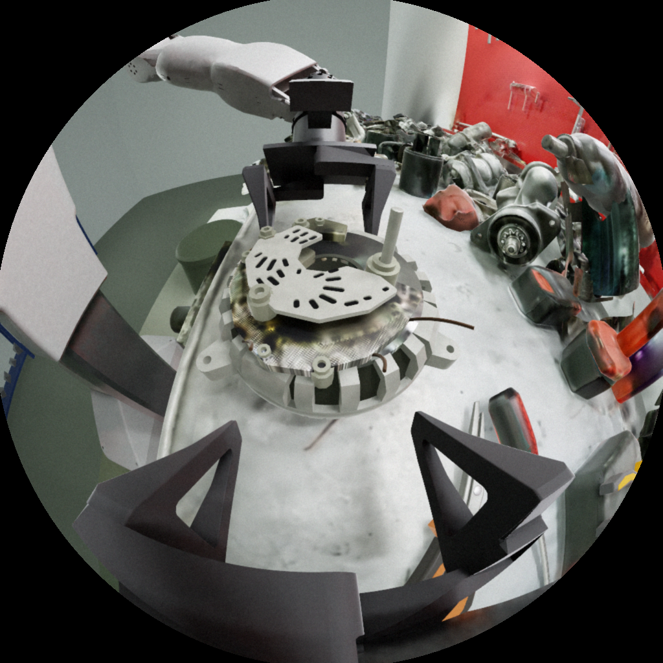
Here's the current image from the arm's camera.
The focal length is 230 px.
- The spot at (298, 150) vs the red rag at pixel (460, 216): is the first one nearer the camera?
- Yes.
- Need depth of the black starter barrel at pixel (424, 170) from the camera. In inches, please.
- 12.8 in.
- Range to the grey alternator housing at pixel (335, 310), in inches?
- 3.6 in.
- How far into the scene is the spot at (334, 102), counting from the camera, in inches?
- 4.0 in.
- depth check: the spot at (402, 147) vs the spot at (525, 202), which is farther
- The spot at (402, 147).
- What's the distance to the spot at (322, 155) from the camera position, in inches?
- 6.2 in.
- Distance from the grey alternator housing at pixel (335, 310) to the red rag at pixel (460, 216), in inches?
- 12.4 in.
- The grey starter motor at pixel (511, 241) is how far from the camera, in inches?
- 8.1 in.
